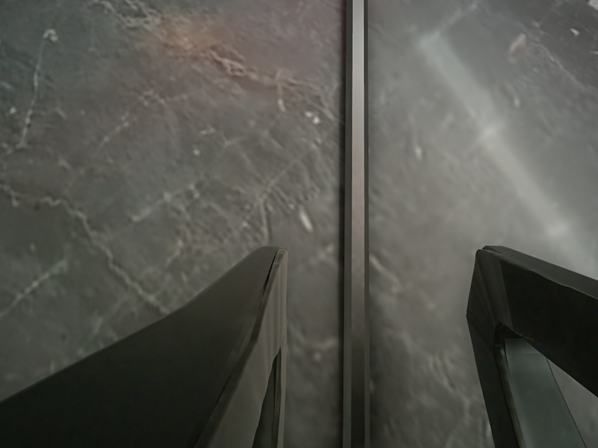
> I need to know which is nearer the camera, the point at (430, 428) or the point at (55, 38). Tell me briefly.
The point at (430, 428), I think.
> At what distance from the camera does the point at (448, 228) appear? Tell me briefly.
About 111 millimetres from the camera.
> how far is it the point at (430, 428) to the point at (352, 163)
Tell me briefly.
Close to 57 millimetres.
